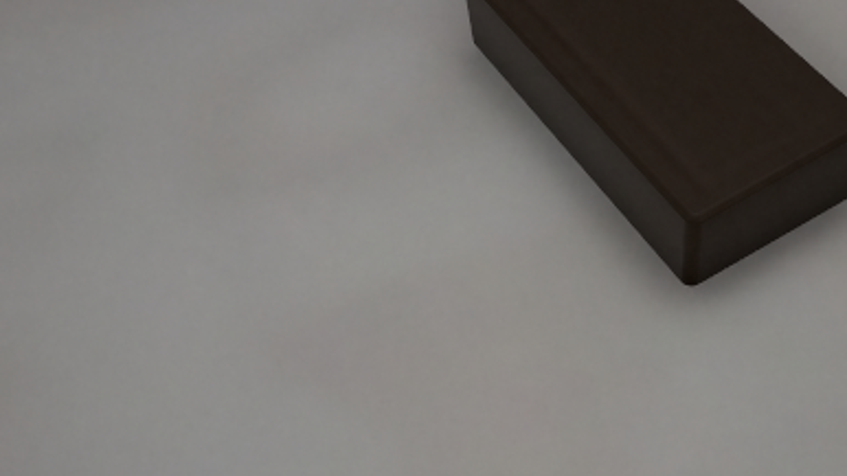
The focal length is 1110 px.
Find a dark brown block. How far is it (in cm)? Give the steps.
Pixel: (622, 44)
Edges: (572, 155), (744, 6)
Apparent size = √((744 - 572)² + (155 - 6)²) = 228 px
True size ≈ 3.0 cm
Depth = focal length × true size / apparent size = 1110 × 3.0 / 228 = 14.6 cm
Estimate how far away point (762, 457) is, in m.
0.129
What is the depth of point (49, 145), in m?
0.168
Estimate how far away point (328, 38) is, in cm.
17.6
